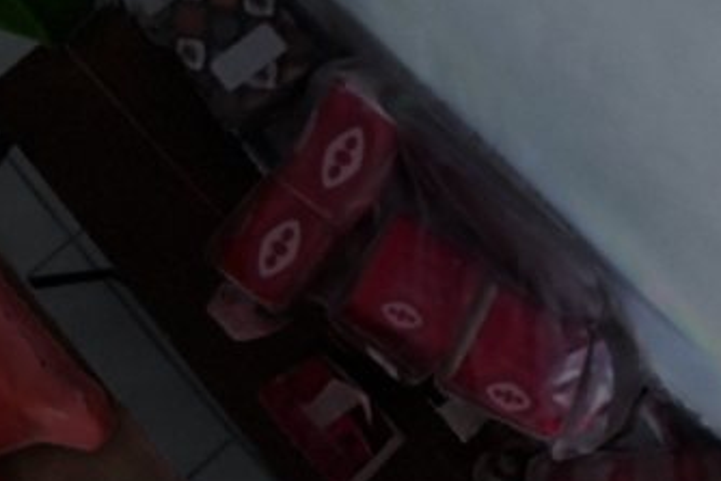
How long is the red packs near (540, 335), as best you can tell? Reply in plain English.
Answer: 37.8 centimetres.
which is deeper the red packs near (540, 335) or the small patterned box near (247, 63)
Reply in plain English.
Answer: Farther: the small patterned box
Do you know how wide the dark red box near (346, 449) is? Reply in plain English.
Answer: That'd be about 7.2 centimetres.
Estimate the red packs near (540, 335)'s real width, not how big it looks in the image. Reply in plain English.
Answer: Just about 20.3 centimetres.
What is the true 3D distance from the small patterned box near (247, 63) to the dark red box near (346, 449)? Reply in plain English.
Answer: About 38.4 centimetres.
